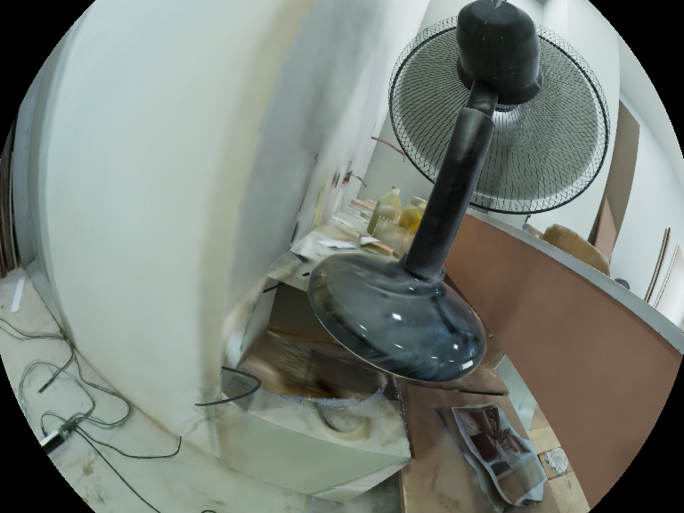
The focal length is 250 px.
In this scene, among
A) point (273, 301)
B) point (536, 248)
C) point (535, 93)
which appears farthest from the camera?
point (273, 301)

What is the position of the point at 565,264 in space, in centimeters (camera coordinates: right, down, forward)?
(34.1, 1.3, 26.5)

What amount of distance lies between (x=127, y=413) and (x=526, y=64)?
1.143 meters

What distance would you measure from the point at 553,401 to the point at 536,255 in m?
0.248

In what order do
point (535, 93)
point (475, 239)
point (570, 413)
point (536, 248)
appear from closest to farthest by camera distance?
point (570, 413) < point (535, 93) < point (536, 248) < point (475, 239)

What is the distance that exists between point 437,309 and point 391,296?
0.067 m

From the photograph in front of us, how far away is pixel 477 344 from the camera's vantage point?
0.922 feet

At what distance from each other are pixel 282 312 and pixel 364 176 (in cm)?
111.6

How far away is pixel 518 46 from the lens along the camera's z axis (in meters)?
0.145

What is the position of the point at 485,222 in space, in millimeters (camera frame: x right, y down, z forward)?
(355, -85, 530)

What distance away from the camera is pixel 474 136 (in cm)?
24.2

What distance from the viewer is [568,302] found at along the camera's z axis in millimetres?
243

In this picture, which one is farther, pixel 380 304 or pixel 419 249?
pixel 419 249

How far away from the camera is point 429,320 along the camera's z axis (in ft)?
0.900

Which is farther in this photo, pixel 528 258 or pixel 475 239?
pixel 475 239

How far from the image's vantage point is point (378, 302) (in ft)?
0.926

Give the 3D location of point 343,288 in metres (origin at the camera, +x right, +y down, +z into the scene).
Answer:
(0.002, 0.039, 0.302)

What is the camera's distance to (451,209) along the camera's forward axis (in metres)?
0.277

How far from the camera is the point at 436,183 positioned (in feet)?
0.942

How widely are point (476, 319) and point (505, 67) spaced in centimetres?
35.6

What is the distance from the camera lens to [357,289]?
0.979 ft

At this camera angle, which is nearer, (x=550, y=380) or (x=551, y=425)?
(x=551, y=425)

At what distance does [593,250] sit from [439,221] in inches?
15.72
